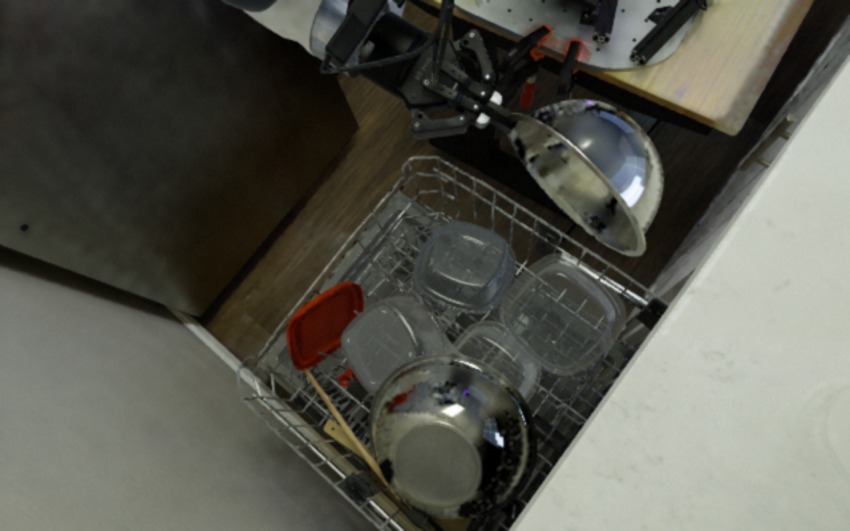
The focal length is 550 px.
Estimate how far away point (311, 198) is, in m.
1.729
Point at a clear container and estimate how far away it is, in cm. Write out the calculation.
Position in the image: (549, 313)
Opposite edges: (522, 274), (602, 354)
Span in the image = sqrt((602 - 522)^2 + (354 - 274)^2) = 113 px
Physical span: about 18.1 cm
Depth = focal length * physical span / span in the image = 550 * 18.1 / 113 = 88.1 cm
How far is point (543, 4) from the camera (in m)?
0.887
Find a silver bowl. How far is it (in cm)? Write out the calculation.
Position in the image: (599, 150)
Opposite edges: (541, 108), (653, 220)
Span in the image = sqrt((653 - 541)^2 + (220 - 108)^2) = 158 px
Physical span: about 15.4 cm
Depth = focal length * physical span / span in the image = 550 * 15.4 / 158 = 53.6 cm
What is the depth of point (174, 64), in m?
1.018
